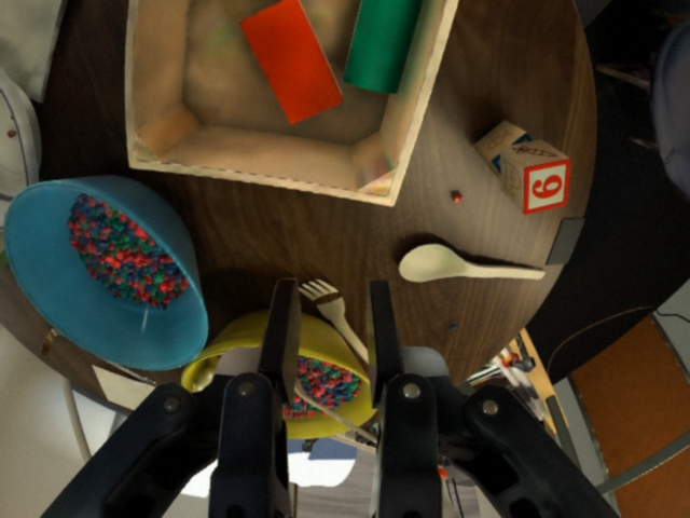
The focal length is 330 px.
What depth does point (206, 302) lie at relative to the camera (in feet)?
0.917

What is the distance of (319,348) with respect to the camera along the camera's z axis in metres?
0.232

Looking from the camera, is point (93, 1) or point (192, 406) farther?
point (93, 1)

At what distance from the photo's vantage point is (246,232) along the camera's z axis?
23.4 centimetres

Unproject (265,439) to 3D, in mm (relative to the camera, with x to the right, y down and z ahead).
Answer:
(-17, 38, 61)

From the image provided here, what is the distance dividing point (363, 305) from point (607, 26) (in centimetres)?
158.4

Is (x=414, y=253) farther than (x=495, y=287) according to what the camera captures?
No

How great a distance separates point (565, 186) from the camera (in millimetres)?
148

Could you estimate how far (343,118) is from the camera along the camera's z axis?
180 millimetres

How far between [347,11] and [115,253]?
0.235 meters

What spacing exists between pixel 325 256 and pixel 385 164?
11.4cm

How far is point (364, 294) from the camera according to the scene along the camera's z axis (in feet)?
0.910

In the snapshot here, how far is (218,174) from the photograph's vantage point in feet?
0.455

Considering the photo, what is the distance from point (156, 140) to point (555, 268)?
32.4cm

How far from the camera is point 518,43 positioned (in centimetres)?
15.1

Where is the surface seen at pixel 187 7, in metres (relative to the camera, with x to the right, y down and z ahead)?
(-0.085, -0.136, 0.128)

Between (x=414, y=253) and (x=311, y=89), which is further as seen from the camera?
(x=414, y=253)
